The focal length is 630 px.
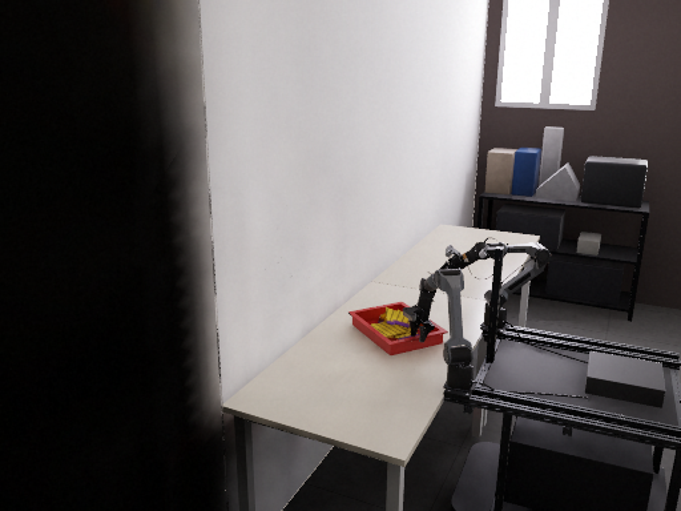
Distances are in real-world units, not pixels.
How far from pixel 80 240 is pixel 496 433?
8.348 feet

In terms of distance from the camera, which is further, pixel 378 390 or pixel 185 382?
pixel 378 390

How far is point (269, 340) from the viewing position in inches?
98.05

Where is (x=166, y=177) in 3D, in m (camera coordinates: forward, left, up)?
(1.813, 0.500, 0.224)

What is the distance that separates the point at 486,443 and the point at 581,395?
0.765 metres

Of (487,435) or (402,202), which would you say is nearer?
(487,435)

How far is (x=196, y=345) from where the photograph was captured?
2.053m

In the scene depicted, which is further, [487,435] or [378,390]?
[487,435]

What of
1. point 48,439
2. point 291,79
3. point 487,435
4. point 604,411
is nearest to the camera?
point 48,439

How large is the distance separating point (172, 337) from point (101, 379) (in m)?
0.288

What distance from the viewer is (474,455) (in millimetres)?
2868

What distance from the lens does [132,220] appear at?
1.710 metres

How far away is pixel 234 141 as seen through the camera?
209.4cm

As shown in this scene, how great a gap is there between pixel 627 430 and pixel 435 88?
2.565 m

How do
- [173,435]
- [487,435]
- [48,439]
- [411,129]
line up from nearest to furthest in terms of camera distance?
[48,439] < [173,435] < [487,435] < [411,129]

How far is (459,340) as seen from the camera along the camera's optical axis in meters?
2.256

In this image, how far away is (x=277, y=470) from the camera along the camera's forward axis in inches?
106.71

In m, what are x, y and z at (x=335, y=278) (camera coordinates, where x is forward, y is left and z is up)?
(2.997, 0.022, -0.111)

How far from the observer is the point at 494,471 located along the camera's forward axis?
276.0 cm

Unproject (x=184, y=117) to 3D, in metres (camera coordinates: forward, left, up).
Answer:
(1.846, 0.458, 0.404)

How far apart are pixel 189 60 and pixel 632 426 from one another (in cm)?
184.8

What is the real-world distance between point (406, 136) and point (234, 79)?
1.745m

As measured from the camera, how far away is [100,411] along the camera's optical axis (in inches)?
66.87
